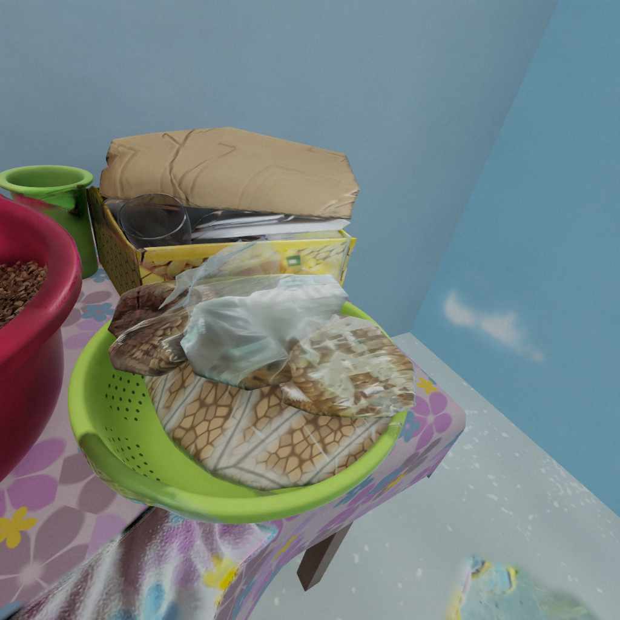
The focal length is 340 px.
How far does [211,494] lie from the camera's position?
0.341 metres

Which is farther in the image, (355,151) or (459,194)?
(459,194)

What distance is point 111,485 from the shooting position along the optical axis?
0.245 metres

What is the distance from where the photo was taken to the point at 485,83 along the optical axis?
130.7 cm

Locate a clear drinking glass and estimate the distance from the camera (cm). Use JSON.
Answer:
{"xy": [173, 227], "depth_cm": 50.7}

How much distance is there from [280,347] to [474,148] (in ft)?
5.249

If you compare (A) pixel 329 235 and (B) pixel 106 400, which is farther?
(A) pixel 329 235

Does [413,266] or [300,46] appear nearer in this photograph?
[300,46]

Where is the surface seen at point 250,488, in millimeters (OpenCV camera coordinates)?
(-51, 155, 292)

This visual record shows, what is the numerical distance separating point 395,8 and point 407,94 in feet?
0.795

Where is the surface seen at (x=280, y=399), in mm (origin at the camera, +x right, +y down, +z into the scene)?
(-27, 81, 307)

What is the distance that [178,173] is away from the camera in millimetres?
464

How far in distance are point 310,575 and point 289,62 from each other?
1413mm

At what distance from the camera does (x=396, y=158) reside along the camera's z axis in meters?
1.297

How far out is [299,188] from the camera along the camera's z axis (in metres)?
0.535

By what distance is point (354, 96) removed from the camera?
1066 millimetres

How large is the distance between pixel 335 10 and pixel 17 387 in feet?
3.634

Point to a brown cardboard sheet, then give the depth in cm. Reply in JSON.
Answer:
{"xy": [220, 172], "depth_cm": 49.1}

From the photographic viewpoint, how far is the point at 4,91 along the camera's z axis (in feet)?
2.235
